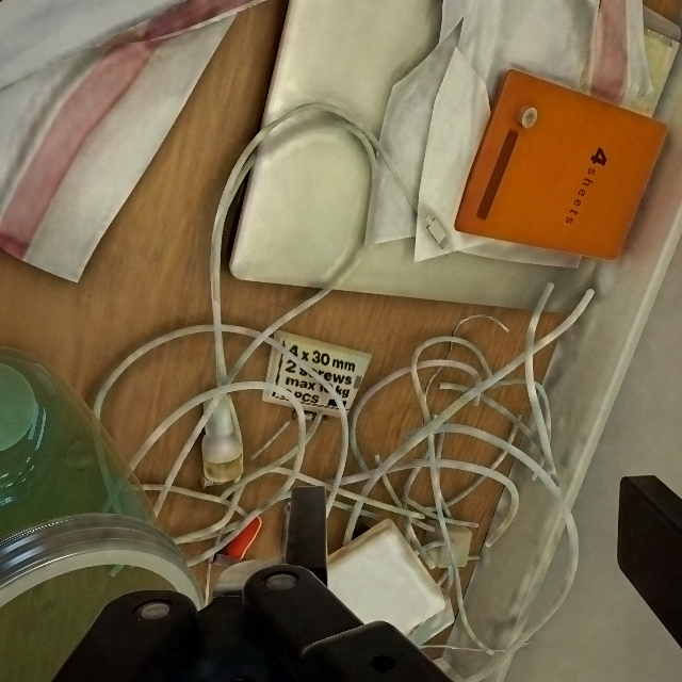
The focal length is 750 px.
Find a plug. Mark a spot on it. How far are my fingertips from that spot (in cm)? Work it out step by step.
Where the fingertips would meet: pixel (468, 510), depth ~ 16.8 cm
Plug: pixel (227, 459), depth ~ 42.2 cm
Ahead = object depth - fingertip depth = 42.2 - 16.8 = 25.4 cm
Right of the fingertips ~ -9.2 cm
Down from the fingertips ~ 2.9 cm
Distance = sqrt(ahead**2 + right**2 + down**2) = sqrt(25.4**2 + (-9.2)**2 + 2.9**2) = 27.2 cm
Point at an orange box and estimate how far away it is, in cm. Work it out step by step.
Location: (520, 180)
Edge pixels: (534, 247), (588, 96)
Apparent size = sqrt((588 - 534)**2 + (247 - 96)**2) = 160 px
Real size ~ 9.8 cm
Distance from the camera = focal length * real size / apparent size = 750 * 9.8 / 160 = 45.9 cm
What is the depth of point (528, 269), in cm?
52.6
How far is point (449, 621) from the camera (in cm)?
57.4
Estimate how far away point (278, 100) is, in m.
0.369
